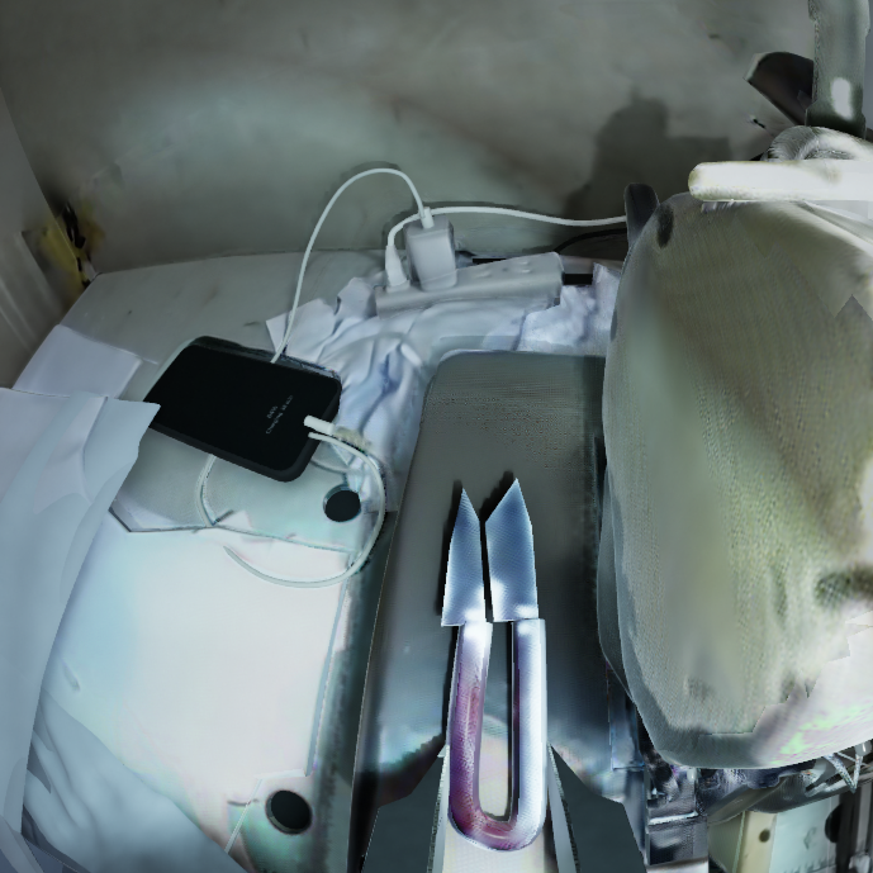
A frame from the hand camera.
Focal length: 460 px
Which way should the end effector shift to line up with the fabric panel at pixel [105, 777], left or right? left
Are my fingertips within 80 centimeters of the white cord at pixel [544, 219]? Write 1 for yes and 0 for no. 1
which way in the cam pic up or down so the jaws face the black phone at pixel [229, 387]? up
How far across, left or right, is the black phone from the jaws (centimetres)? left 18.7 centimeters
